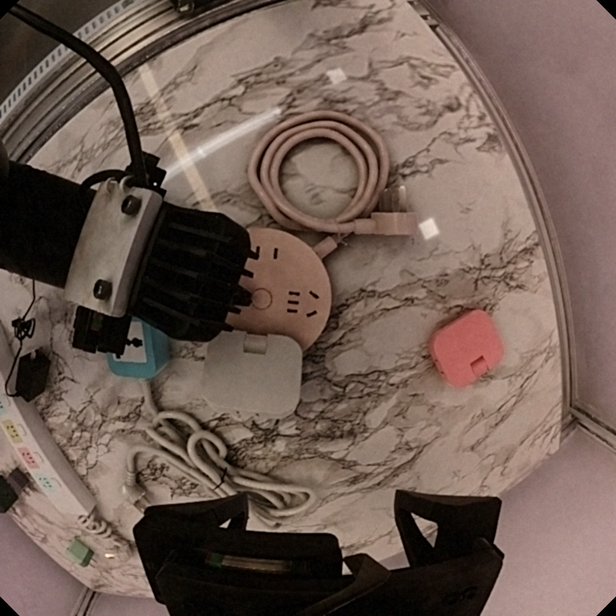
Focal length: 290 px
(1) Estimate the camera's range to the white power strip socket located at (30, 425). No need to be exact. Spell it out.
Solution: twenty-two centimetres
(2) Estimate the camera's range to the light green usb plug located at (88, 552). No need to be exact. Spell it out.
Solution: twenty-eight centimetres
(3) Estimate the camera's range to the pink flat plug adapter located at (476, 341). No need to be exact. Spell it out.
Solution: twenty-three centimetres
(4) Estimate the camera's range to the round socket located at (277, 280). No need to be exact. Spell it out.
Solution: twenty centimetres
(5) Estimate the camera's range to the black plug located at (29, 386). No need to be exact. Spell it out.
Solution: twenty centimetres
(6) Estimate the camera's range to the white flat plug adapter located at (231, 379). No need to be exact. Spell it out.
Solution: eighteen centimetres
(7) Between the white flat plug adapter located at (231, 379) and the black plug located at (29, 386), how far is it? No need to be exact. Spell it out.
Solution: twenty-five centimetres
